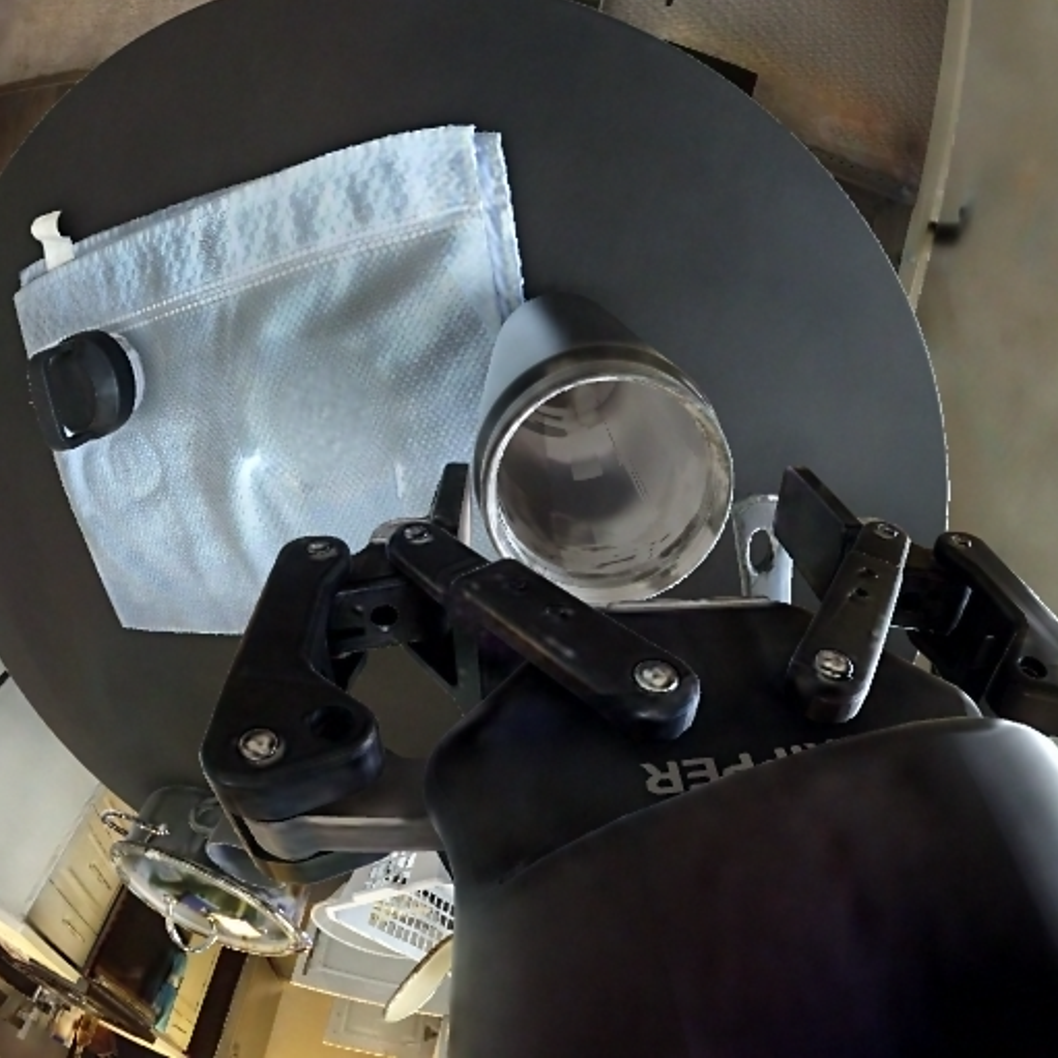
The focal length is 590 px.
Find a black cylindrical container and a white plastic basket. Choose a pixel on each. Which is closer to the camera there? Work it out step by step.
Black cylindrical container: at (564, 495), depth ~ 26.4 cm
White plastic basket: at (429, 866), depth ~ 45.1 cm
Comparison: 26.4 < 45.1
Closer to the camera: black cylindrical container
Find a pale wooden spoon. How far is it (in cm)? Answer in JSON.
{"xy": [423, 984], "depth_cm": 31.5}
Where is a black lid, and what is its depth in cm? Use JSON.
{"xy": [63, 375], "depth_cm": 30.9}
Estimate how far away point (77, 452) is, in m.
0.384
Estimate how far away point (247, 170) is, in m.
0.321
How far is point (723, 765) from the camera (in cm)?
6.4
